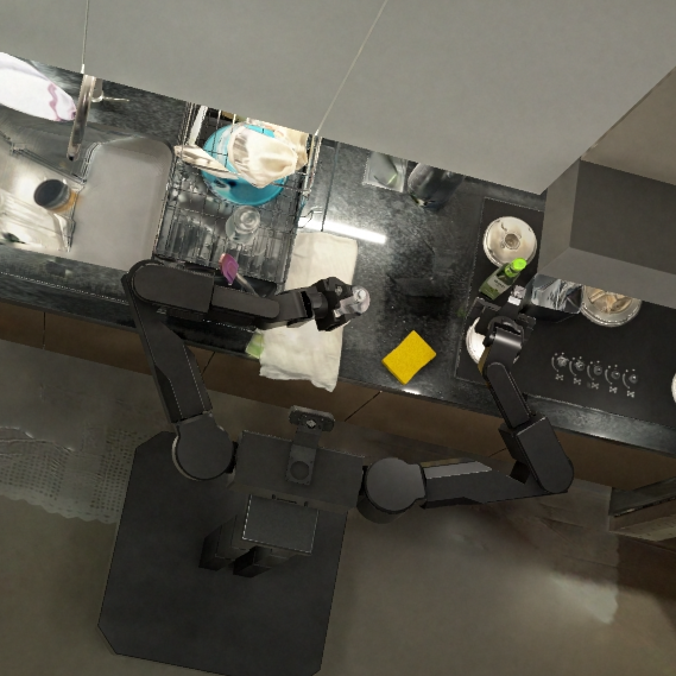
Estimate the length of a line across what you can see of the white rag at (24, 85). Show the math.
Real size ≈ 11.5 cm
Opposite edges: (14, 109), (34, 66)
Size in pixels = √((34 − 14)² + (109 − 66)²) = 47 px
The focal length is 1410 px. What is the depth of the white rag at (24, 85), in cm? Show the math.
Distance = focal length × real size / size in pixels = 1410 × 11.5 / 47 = 345.0 cm
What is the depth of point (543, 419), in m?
2.980
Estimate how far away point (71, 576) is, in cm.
394.3
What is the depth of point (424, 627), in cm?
407.5
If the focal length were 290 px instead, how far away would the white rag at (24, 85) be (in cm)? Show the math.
Distance = focal length × real size / size in pixels = 290 × 11.5 / 47 = 71.0 cm
